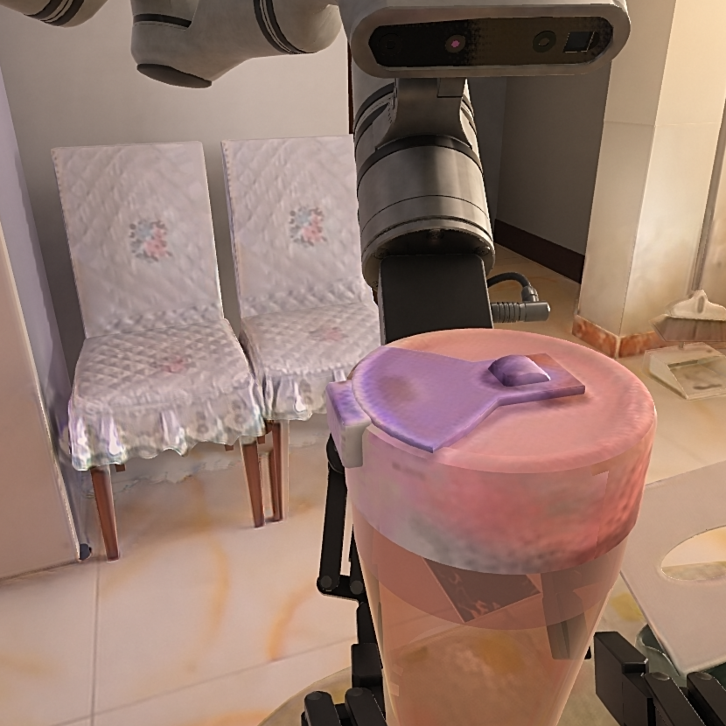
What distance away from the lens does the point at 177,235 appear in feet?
5.838

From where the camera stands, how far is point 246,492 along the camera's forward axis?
1.914 m

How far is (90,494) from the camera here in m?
1.906

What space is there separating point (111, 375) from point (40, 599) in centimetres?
57.0

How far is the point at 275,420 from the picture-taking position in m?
1.636

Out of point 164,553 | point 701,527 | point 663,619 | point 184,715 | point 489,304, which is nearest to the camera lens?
point 489,304

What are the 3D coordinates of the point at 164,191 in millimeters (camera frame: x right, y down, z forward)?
(-555, -481, 1739)

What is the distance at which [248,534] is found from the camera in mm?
1741

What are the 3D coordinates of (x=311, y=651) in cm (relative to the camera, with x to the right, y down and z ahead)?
(-11.3, 63.5, 139.2)

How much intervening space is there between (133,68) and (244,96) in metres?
0.323

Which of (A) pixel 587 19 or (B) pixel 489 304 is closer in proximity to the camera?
(A) pixel 587 19

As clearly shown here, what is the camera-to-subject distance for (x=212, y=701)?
4.205 ft

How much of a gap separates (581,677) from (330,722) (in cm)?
37.4

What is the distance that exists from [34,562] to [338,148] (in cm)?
140.3

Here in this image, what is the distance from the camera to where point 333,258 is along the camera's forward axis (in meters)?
1.955

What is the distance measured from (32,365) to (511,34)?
142.6cm

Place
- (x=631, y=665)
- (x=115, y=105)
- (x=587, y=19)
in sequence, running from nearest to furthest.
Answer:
(x=631, y=665) → (x=587, y=19) → (x=115, y=105)

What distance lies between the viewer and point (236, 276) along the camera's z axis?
6.231 feet

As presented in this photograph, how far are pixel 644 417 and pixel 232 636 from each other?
1.467 meters

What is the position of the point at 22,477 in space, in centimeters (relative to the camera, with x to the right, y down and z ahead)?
(-79.9, 26.7, 146.3)

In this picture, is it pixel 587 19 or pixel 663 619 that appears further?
pixel 663 619

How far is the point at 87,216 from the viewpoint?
1689mm

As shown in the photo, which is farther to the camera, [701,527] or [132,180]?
[132,180]
